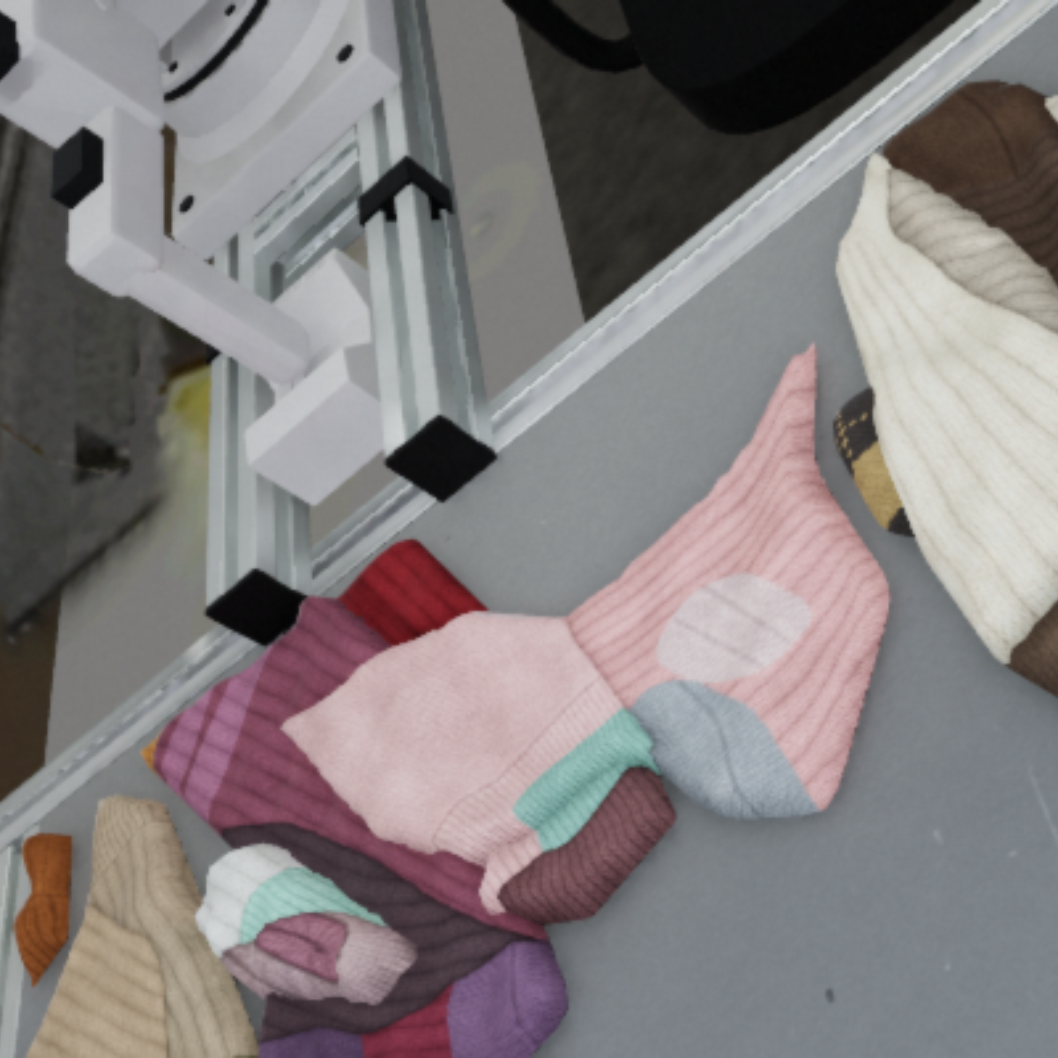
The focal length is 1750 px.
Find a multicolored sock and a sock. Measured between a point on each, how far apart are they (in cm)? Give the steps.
Multicolored sock: at (289, 948), depth ≈ 55.6 cm
Sock: at (525, 876), depth ≈ 52.2 cm
Difference in the image plane ≈ 8.5 cm
Depth difference = 55.6 − 52.2 = 3.4 cm
Straight-line distance = √(difference in the image plane² + depth difference²) = √(8.5² + 3.4²) = 9.2 cm
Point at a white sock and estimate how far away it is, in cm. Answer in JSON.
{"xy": [958, 310], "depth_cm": 52.9}
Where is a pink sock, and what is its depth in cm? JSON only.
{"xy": [773, 678], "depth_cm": 50.1}
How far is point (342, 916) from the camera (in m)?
0.563
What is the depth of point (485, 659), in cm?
59.3
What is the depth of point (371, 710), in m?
0.609
